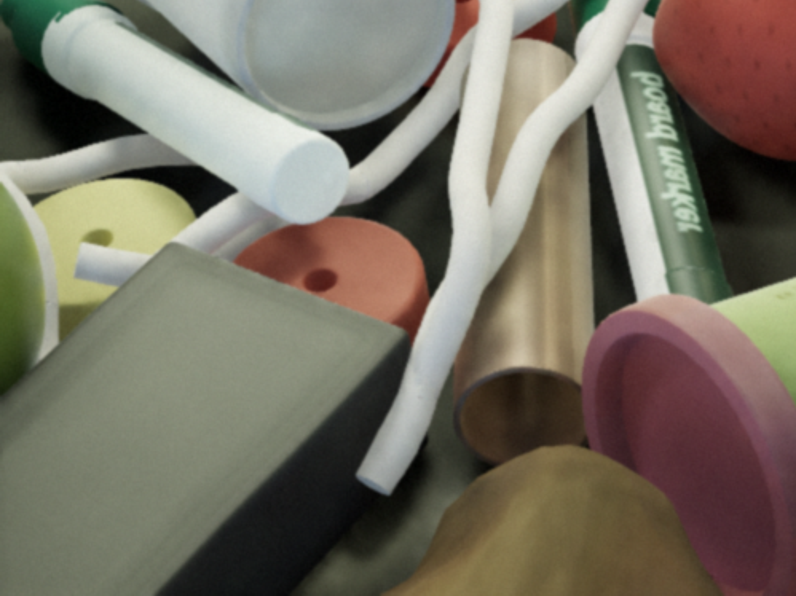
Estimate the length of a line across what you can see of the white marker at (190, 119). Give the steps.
Real size ≈ 1.5 cm
Edge pixels: (173, 148), (217, 76)
Size in pixels = √((217 - 173)² + (148 - 76)²) = 84 px
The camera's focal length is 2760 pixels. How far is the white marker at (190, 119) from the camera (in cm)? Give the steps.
Distance = focal length · real size / size in pixels = 2760 · 1.5 / 84 = 49.3 cm
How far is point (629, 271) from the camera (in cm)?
49.2
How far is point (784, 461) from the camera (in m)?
0.392
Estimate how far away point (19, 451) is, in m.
0.434
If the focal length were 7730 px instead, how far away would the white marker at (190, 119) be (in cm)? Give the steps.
Distance = focal length · real size / size in pixels = 7730 · 1.5 / 84 = 138.0 cm
